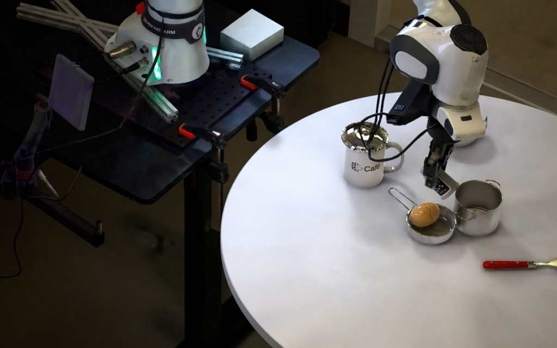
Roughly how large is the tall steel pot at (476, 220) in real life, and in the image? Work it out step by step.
Physical size ≈ 11.3 cm
Edges: (478, 180), (478, 235)
Apparent size = 235 - 180 = 55 px
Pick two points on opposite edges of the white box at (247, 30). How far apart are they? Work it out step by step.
Physical size ≈ 9.7 cm
Edges: (238, 18), (263, 53)
Apparent size = sqrt((263 - 238)^2 + (53 - 18)^2) = 43 px
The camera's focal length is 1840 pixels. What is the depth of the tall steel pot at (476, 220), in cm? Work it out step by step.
Distance from the camera = focal length * physical size / apparent size = 1840 * 11.3 / 55 = 378.0 cm
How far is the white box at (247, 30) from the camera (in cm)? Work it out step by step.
Distance from the camera = focal length * physical size / apparent size = 1840 * 9.7 / 43 = 415.1 cm
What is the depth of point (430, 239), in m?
3.563
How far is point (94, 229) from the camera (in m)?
3.130
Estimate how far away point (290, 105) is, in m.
5.053
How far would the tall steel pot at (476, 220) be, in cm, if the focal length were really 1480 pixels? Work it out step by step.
Distance from the camera = focal length * physical size / apparent size = 1480 * 11.3 / 55 = 304.1 cm
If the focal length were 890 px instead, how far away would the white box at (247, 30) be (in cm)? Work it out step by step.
Distance from the camera = focal length * physical size / apparent size = 890 * 9.7 / 43 = 200.8 cm
